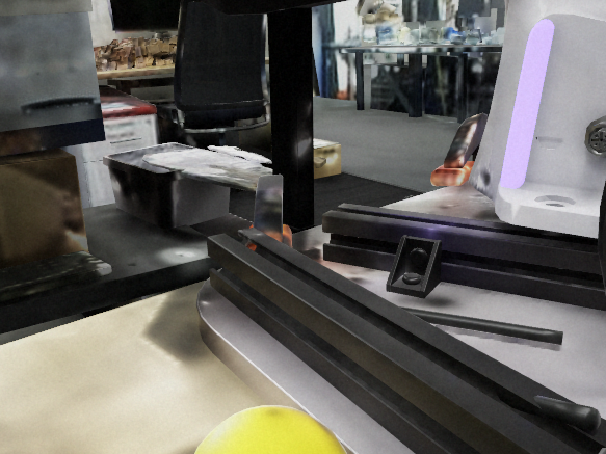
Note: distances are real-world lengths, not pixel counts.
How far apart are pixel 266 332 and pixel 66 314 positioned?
102.8 cm

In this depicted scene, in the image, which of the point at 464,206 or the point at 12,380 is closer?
the point at 12,380

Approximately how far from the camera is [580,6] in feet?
0.85

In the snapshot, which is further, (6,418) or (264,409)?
(6,418)

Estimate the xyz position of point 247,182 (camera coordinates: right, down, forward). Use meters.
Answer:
(-0.121, -0.098, 1.378)

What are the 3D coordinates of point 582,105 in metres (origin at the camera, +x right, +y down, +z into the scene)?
(0.119, -0.052, 0.265)

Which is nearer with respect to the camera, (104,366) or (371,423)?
(371,423)

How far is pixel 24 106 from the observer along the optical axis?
1221 mm

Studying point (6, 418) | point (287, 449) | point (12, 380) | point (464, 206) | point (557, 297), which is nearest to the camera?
point (287, 449)

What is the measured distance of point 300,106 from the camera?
111.5 centimetres

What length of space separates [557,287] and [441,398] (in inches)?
5.10

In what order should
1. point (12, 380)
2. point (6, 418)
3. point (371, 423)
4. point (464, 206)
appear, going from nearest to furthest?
point (371, 423)
point (6, 418)
point (12, 380)
point (464, 206)

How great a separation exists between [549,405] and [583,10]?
179mm

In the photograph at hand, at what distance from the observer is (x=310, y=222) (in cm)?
119.4

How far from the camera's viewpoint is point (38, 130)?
124.8 centimetres

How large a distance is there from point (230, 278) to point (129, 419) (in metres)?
0.09

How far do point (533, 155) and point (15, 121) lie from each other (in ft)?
3.79

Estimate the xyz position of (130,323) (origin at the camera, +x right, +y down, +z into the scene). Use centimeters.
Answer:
(-8.0, 4.5, 29.1)

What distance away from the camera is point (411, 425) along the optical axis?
0.574ft

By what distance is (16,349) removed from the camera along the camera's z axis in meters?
0.27

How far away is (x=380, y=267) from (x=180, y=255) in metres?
1.08

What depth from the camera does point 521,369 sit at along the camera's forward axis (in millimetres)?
219

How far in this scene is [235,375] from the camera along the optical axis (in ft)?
0.80
